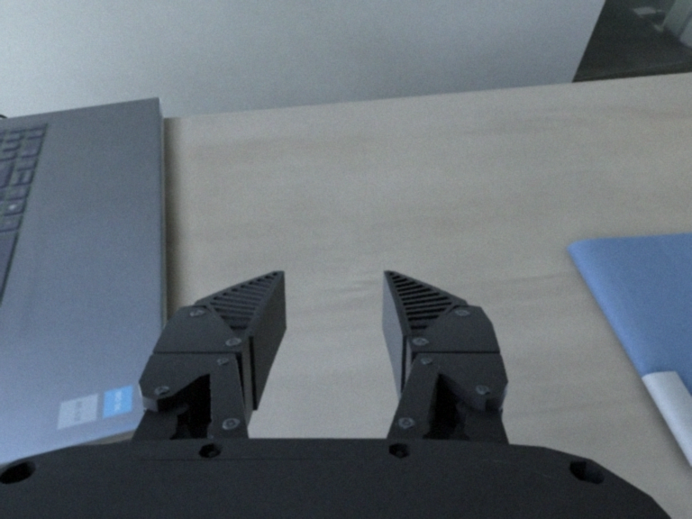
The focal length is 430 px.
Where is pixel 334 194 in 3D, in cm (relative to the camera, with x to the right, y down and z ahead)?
(-1.0, -5.9, 39.0)

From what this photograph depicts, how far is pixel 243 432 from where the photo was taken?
0.08 m

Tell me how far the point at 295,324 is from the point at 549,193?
254 mm

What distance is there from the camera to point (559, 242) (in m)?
0.35

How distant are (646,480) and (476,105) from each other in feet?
1.22

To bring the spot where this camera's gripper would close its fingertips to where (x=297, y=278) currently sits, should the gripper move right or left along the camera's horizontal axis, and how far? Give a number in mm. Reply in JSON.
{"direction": "left", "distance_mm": 32}

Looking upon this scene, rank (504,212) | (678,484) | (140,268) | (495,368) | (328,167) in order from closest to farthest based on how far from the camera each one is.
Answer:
(495,368)
(678,484)
(140,268)
(504,212)
(328,167)

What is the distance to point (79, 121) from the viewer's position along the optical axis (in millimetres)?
440

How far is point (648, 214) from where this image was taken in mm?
367

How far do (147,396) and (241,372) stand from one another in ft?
0.09

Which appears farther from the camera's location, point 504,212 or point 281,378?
point 504,212

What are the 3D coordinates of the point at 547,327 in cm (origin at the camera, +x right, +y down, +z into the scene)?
(14.1, 4.8, 30.2)

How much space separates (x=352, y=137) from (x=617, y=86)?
0.31 metres

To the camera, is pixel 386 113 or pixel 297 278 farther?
pixel 386 113

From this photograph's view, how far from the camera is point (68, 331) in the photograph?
0.29 metres

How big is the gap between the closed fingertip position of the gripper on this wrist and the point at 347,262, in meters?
0.15

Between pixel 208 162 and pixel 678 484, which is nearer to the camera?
pixel 678 484

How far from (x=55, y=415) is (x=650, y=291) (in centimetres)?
40.0

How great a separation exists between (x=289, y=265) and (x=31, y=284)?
18.7 cm

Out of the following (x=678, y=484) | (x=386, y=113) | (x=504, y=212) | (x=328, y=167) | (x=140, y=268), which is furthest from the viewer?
(x=386, y=113)

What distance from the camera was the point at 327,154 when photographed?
1.393 ft

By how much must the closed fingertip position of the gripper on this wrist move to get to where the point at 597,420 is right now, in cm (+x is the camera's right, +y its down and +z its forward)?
(15.8, 8.0, 7.1)

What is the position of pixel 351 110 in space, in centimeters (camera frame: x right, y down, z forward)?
(0.6, -16.2, 47.0)

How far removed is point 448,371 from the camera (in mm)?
105

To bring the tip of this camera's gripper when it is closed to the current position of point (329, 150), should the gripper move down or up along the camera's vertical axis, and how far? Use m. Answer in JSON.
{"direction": "up", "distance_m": 0.125}

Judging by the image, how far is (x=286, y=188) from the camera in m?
0.40

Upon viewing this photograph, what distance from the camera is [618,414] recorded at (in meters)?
0.27
